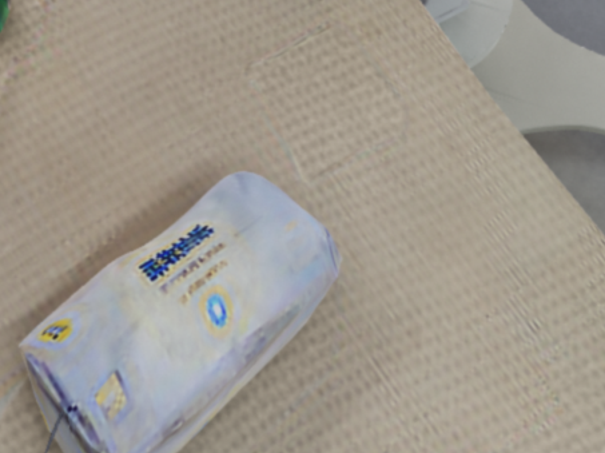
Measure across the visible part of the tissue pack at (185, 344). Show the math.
True size ≈ 12.2 cm
Edge pixels: (106, 265), (235, 394)
Size in pixels = sqrt((235 - 106)^2 + (394 - 265)^2) = 182 px
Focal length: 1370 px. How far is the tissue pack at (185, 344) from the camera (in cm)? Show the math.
Depth = focal length * true size / size in pixels = 1370 * 12.2 / 182 = 91.8 cm
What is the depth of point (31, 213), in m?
1.021
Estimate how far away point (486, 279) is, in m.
1.003
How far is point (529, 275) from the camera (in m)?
1.005
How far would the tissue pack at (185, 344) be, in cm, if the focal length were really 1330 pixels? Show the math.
Depth = focal length * true size / size in pixels = 1330 * 12.2 / 182 = 89.2 cm
